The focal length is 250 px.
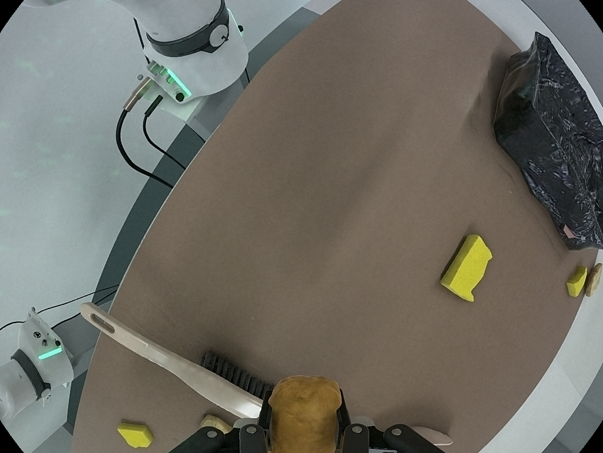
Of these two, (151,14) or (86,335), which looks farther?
(86,335)

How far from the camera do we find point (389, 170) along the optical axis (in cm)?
27.0

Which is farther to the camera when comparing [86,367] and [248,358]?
[86,367]

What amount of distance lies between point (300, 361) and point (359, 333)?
80 millimetres

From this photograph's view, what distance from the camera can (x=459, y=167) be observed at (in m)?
0.272

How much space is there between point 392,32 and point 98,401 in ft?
2.640

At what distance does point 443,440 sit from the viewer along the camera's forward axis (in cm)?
23.9

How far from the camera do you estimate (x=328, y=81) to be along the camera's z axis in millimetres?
267

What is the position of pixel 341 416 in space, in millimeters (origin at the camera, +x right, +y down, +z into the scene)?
(21, 99, 101)

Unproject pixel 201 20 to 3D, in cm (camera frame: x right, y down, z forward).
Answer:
(-12.4, -25.3, 21.1)

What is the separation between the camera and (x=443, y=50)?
0.882 ft

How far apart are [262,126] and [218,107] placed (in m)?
0.255

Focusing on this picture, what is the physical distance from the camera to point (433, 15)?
0.267 metres

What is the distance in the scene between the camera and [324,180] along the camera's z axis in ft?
0.882

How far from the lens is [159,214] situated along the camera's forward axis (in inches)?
10.46

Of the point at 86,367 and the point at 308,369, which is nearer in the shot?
the point at 308,369

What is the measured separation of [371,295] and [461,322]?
150mm
